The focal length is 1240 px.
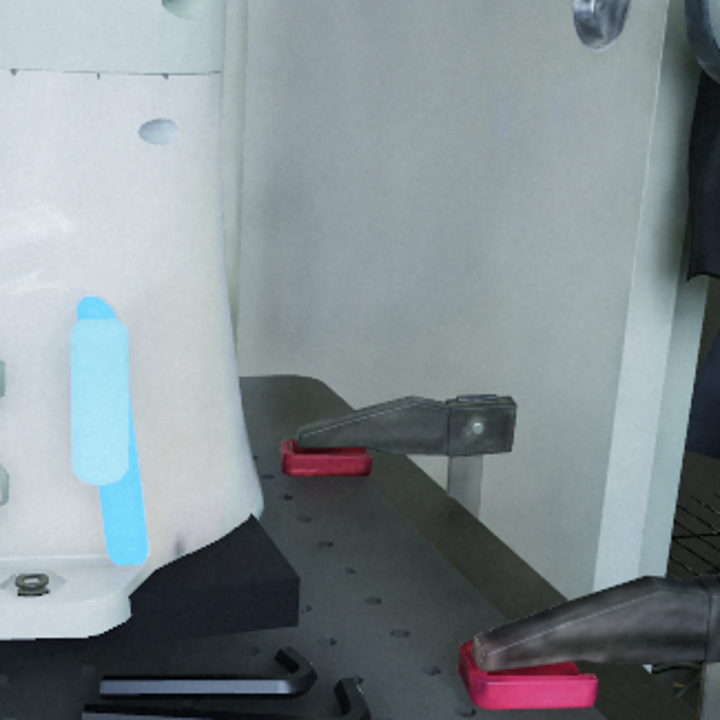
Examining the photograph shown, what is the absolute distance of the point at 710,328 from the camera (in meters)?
1.725

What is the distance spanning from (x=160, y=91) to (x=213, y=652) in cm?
17.3

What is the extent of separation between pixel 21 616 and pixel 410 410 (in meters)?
0.260

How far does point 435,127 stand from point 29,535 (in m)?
0.712

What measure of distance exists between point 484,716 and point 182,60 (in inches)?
8.09

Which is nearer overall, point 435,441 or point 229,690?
point 229,690

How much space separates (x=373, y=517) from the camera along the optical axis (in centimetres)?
50.6

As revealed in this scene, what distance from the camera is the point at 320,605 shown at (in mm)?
425

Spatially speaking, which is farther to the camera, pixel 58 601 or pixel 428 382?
pixel 428 382

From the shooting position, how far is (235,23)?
146.5 centimetres

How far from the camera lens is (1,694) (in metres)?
0.358

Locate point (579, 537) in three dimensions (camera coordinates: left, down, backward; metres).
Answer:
(-0.145, 0.118, -0.820)

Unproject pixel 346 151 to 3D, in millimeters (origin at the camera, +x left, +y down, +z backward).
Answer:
(12, -194, -1164)

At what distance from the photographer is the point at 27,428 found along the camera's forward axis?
0.328 m

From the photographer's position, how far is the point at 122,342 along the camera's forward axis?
319mm

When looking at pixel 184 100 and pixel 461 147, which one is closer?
pixel 184 100

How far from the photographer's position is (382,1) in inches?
42.37

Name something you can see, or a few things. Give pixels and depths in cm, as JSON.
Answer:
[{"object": "short hex key", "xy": [291, 661], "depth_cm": 37.4}]
